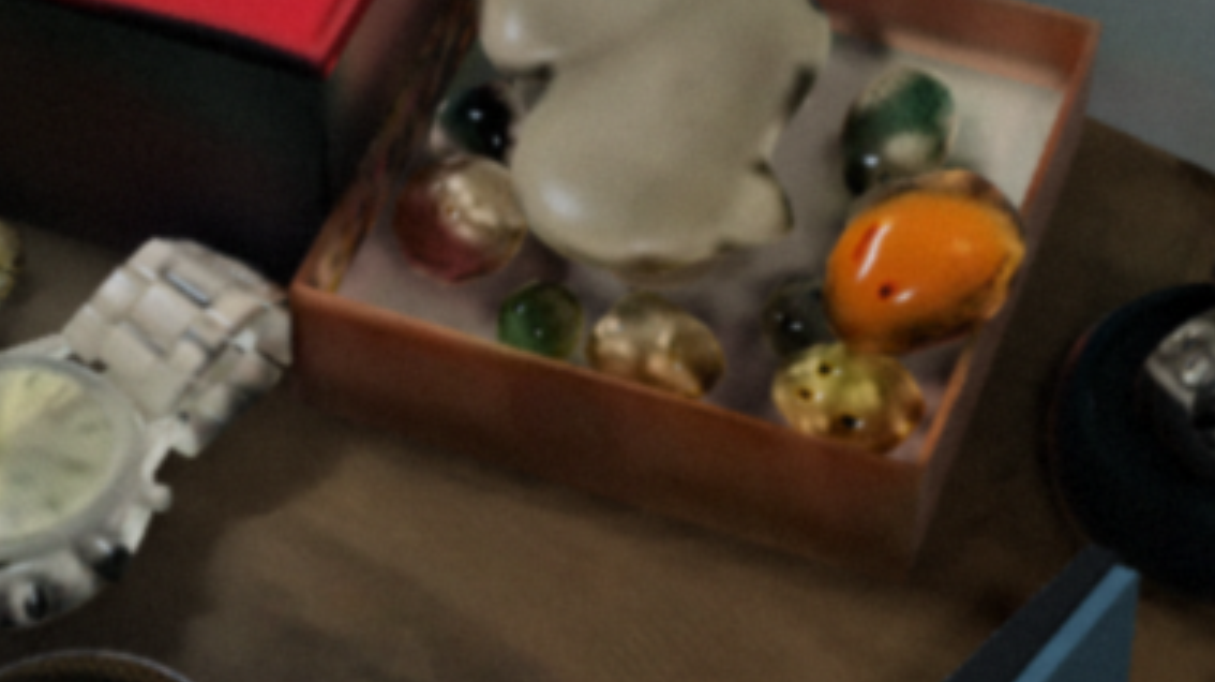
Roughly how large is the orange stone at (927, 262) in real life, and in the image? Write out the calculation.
True size ≈ 3.2 cm
Endpoints: (845, 345), (1000, 190)
Size in the image = √((1000 - 845)² + (345 - 190)²) = 219 px
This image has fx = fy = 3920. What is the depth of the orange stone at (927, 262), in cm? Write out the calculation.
Distance = focal length × true size / size in the image = 3920 × 3.2 / 219 = 57.3 cm
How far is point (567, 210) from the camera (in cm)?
53.4
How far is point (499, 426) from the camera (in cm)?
55.2
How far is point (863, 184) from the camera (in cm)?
57.0
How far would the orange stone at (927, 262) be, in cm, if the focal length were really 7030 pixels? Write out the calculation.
Distance = focal length × true size / size in the image = 7030 × 3.2 / 219 = 102.7 cm
